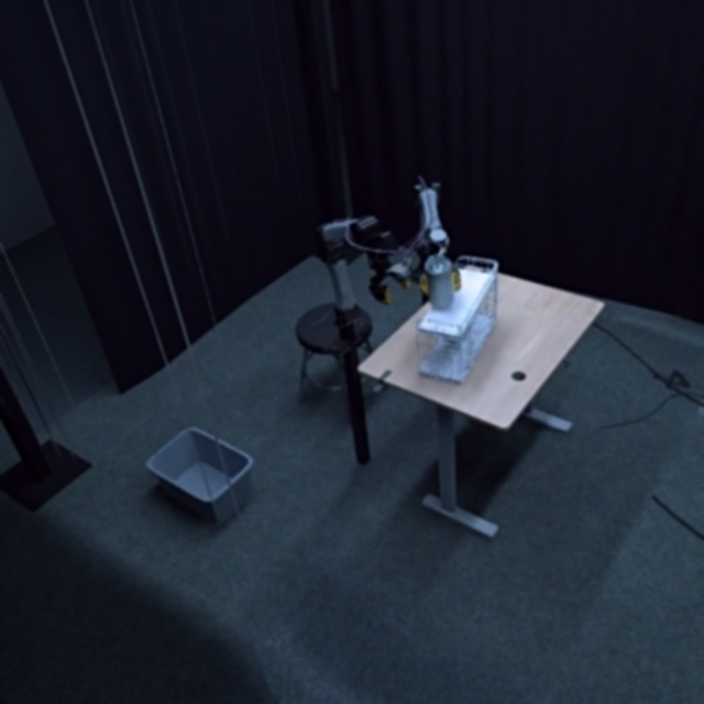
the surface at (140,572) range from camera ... 2.90 metres.
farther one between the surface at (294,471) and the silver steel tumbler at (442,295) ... The surface at (294,471).
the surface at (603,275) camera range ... 3.92 metres.
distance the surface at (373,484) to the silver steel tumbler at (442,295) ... 0.98 metres.
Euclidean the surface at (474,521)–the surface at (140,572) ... 1.30 metres.
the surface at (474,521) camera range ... 2.88 metres.
